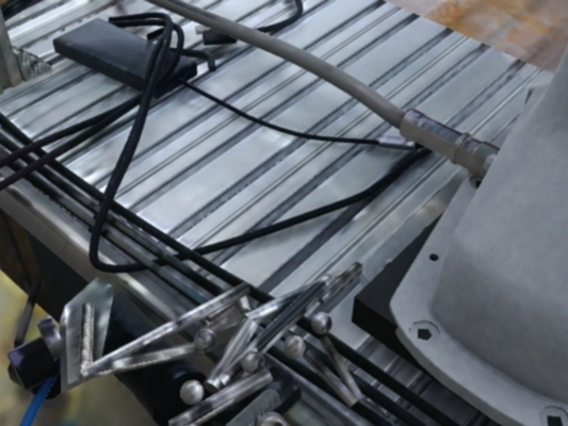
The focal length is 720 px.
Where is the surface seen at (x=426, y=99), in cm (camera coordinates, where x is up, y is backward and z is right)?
(9.8, -62.8, 12.4)

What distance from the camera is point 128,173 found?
56.1cm

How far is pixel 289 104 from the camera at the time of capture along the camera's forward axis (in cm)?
63.9

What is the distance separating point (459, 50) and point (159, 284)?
370mm

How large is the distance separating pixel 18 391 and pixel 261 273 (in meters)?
0.174

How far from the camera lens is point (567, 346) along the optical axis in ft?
1.158

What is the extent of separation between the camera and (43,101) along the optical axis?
638 mm

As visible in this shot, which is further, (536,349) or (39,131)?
(39,131)

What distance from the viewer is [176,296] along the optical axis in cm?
49.3

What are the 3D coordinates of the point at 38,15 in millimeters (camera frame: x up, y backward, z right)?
(201, -734, -249)

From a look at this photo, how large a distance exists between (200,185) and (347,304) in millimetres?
153

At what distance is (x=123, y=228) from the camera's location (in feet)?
1.658

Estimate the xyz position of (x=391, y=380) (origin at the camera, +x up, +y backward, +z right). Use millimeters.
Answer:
(-98, -424, 63)

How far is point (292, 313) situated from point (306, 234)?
0.429ft

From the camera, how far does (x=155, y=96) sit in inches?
24.26

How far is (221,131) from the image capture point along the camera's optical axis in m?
0.596

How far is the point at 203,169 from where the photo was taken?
0.564 m

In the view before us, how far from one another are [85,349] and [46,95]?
0.327 meters

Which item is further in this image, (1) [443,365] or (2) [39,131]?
(2) [39,131]

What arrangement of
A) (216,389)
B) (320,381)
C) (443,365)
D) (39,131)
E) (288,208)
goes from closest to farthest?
(216,389) < (443,365) < (320,381) < (288,208) < (39,131)

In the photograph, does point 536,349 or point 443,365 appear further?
point 443,365

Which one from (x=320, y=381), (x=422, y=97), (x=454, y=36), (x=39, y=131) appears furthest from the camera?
(x=454, y=36)

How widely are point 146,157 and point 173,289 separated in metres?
0.139
